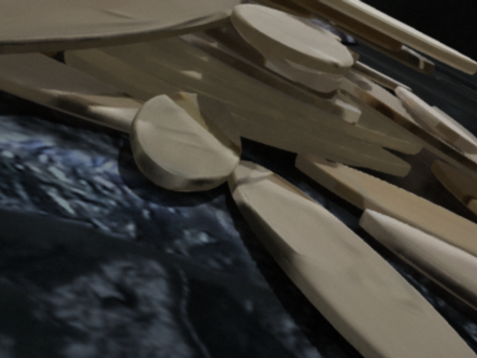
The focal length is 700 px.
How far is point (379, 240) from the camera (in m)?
0.150
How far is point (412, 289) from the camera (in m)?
0.125
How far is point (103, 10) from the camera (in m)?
0.151
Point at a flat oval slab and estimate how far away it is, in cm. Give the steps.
Pixel: (321, 52)
Edges: (230, 16), (352, 64)
Size in pixels = √((352 − 230)² + (64 − 16)²) = 131 px
Real size ≈ 3.0 cm
Distance from the camera = focal length × real size ÷ size in pixels = 700 × 3.0 ÷ 131 = 16.0 cm
